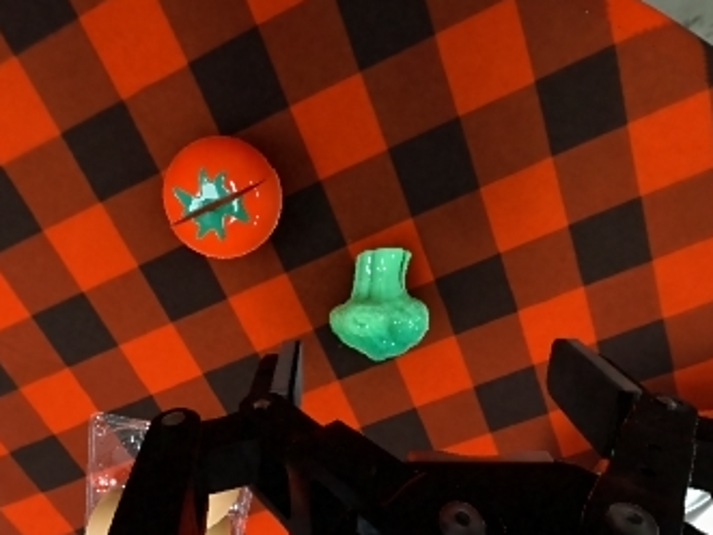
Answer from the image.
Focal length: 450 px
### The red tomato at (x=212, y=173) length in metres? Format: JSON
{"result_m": 0.049}

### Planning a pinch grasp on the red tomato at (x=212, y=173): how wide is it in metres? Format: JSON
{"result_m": 0.031}

